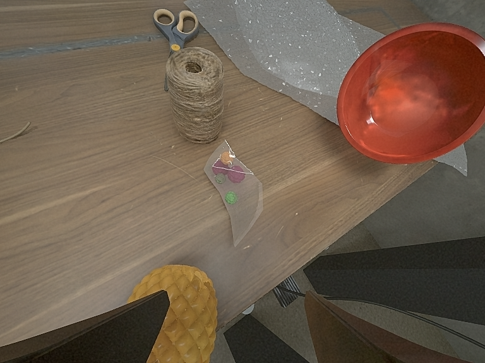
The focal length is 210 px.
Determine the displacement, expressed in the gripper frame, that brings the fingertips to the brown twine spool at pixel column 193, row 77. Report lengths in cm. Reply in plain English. That's 6 centimeters left, 11 centimeters up and 18 centimeters forward.
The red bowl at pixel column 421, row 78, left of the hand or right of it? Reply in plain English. Right, judging by the image.
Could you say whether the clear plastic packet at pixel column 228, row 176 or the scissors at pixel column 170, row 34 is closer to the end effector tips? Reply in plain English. It's the clear plastic packet that's closer.
